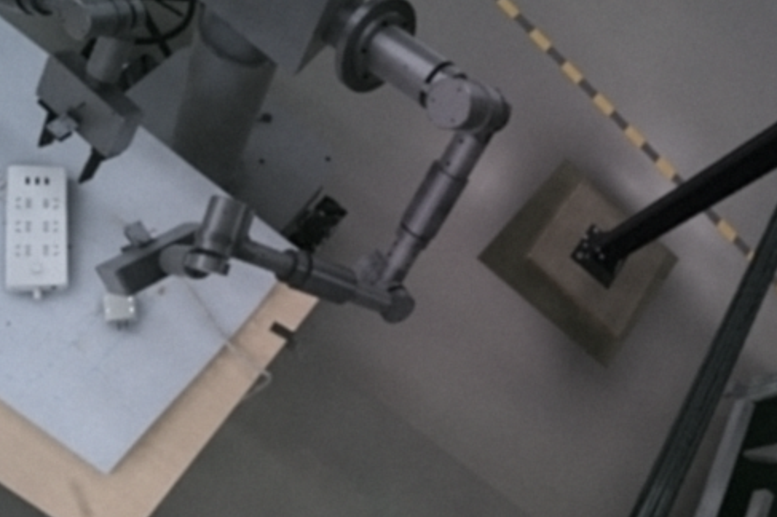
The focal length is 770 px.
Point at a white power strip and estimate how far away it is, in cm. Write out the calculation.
Position in the image: (37, 222)
Edges: (36, 166), (36, 297)
Span in the image = 297 - 166 = 131 px
Actual span ≈ 22.9 cm
Distance from the camera = focal length * actual span / span in the image = 770 * 22.9 / 131 = 134.6 cm
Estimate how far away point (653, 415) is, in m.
2.54
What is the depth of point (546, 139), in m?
2.77
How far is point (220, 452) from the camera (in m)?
1.91
